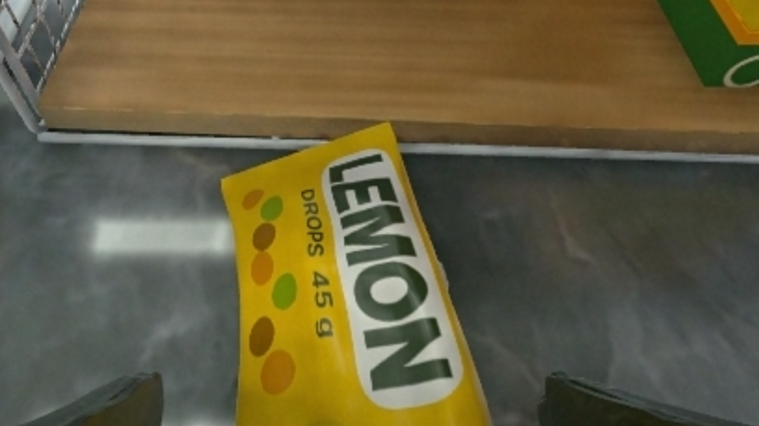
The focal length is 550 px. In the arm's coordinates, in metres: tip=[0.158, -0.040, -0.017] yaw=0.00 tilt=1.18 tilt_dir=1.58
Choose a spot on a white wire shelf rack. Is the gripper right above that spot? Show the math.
White wire shelf rack: at (168, 17)
Where the gripper would land: (351, 391)
Error right in the image ~ -0.059 m
Error up in the image ~ 0.125 m
Image right, in the arm's axes = (cos(yaw), sin(yaw)) = (cos(0.00), sin(0.00)) = (1.000, 0.000)
Image up, in the arm's axes = (-sin(yaw), cos(yaw)) = (0.000, 1.000)
Move = error right * image right + error up * image up = -0.059 * (1.000, 0.000) + 0.125 * (0.000, 1.000) = (-0.059, 0.125) m
Goal = tip + move = (0.158, -0.040) + (-0.059, 0.125) = (0.099, 0.085) m
Length of the move = sqrt((-0.059)**2 + 0.125**2) = 0.138 m
Lined up (within 0.02 m)? 0.138 >= 0.02, so no
